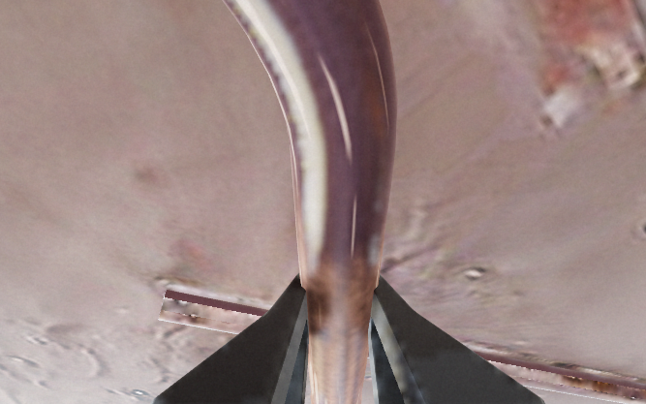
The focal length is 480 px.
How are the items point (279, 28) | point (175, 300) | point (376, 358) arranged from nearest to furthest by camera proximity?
point (279, 28) < point (376, 358) < point (175, 300)

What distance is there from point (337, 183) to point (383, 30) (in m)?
0.029

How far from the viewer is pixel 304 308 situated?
0.413 feet

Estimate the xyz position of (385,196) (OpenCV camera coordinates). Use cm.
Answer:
(1.3, -0.1, 10.0)

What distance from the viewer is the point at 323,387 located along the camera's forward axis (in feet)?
0.572

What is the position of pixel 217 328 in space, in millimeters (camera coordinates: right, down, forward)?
(-71, 85, 322)

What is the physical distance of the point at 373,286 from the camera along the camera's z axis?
12.5cm

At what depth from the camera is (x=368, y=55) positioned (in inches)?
2.84

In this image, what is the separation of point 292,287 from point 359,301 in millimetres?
19

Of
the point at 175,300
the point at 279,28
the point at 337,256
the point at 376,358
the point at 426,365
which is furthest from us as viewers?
the point at 175,300

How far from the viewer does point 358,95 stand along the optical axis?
7.5 cm

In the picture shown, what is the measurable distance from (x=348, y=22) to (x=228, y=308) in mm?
283

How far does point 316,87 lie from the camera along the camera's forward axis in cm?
7.3

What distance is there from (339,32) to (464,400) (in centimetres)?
5.9

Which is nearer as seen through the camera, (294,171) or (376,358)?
(294,171)

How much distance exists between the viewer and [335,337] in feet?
0.457

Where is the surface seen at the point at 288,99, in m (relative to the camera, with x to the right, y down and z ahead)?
(-0.006, -0.017, 0.078)

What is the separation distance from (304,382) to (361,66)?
93 millimetres

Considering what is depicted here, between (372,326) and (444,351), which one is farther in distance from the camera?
(372,326)

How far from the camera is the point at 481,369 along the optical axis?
0.085 metres

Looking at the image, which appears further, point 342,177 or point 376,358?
point 376,358

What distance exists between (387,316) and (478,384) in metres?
0.032

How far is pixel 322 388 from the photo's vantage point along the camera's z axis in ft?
0.579
